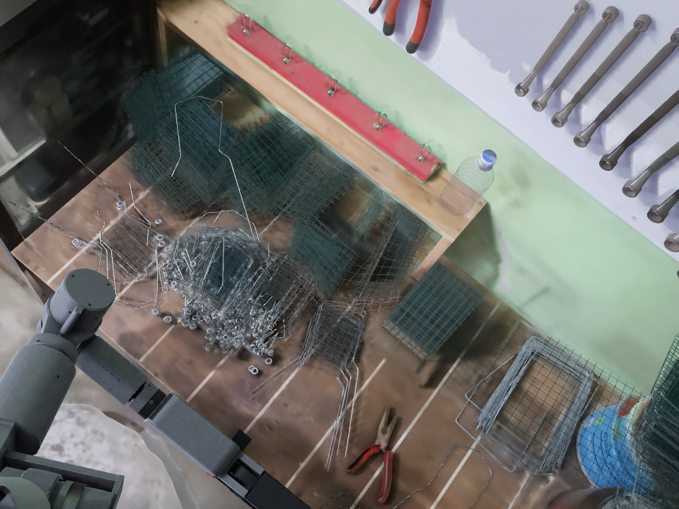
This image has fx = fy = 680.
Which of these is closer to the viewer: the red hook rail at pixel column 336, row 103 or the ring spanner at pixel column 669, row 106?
ring spanner

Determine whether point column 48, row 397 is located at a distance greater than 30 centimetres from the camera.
Yes

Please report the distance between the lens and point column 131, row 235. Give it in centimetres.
105.8

